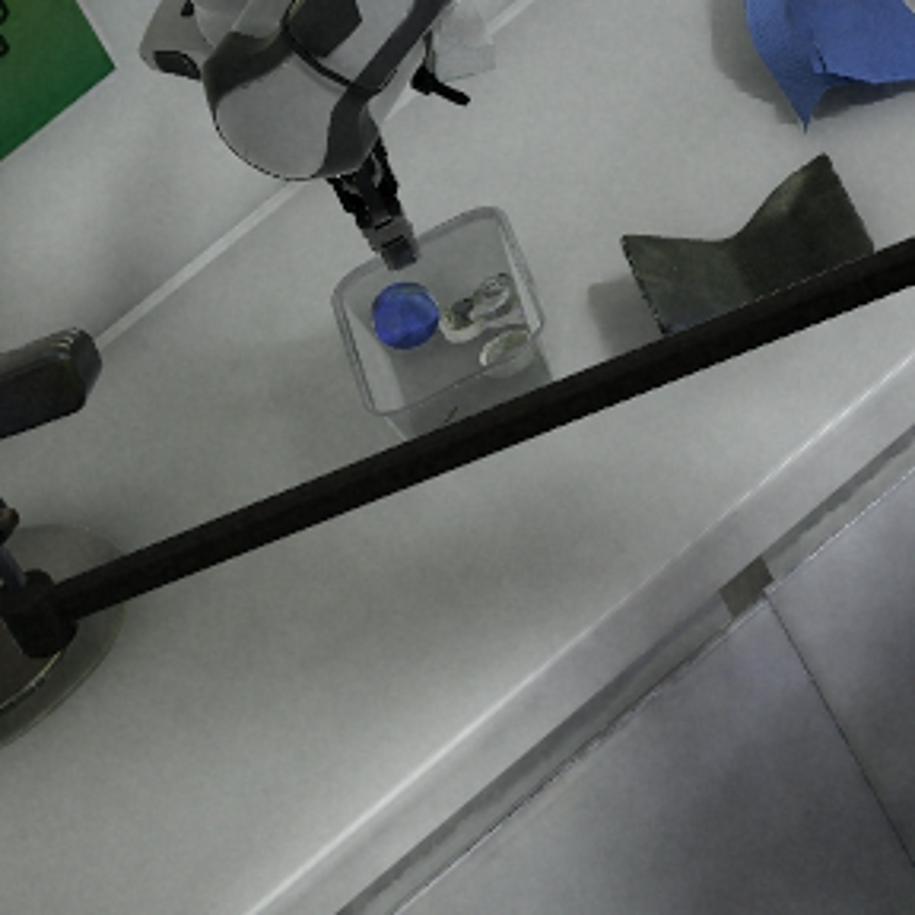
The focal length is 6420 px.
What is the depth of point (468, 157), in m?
3.946
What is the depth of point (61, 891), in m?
3.530
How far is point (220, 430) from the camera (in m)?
3.828
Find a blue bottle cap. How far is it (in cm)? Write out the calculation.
Pixel: (408, 312)
Edges: (372, 316), (437, 316)
Size in the image = 437 - 372 = 65 px
Actual size ≈ 3.9 cm
Depth = focal length × actual size / size in the image = 6420 × 3.9 / 65 = 385.2 cm
